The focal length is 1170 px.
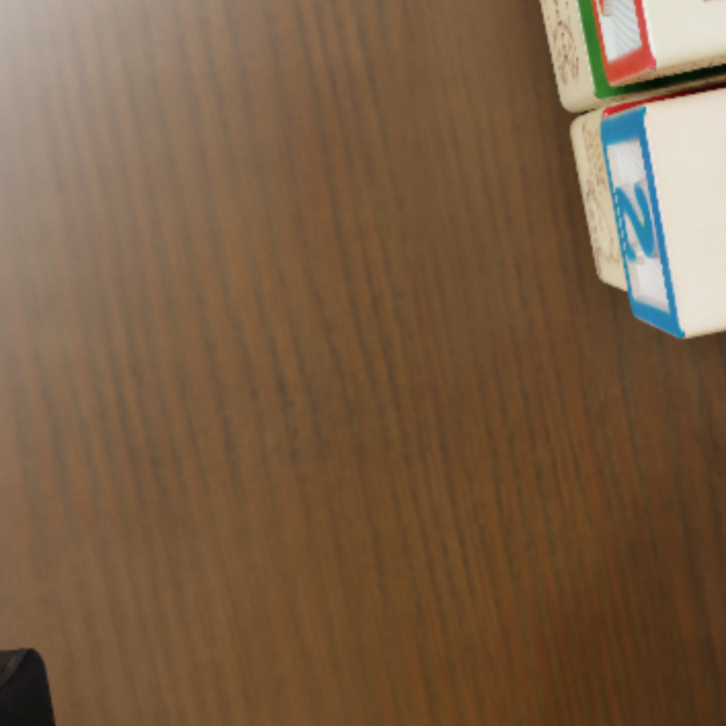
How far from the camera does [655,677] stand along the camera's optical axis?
21.5cm

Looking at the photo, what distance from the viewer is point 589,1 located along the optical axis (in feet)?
0.552

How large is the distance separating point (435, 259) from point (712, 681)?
9.3cm

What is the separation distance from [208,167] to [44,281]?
0.035m

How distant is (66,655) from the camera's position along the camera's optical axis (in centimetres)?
21.6

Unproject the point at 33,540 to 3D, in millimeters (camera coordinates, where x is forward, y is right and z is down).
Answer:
(213, -59, 31)

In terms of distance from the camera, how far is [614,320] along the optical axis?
205mm

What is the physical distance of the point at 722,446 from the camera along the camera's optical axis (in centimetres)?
20.8

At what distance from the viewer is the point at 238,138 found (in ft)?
0.661

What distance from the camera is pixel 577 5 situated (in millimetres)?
168

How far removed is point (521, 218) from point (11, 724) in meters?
0.136

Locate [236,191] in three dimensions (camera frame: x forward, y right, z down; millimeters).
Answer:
(203, -22, -30)

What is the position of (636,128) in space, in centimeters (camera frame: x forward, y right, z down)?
(14.6, 3.5, -3.0)

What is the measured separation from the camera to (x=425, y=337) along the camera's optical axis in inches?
8.11

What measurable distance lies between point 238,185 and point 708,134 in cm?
8.9

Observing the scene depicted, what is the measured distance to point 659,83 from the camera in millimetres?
170

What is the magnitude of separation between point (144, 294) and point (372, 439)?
47mm

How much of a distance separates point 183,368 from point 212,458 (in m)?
0.017
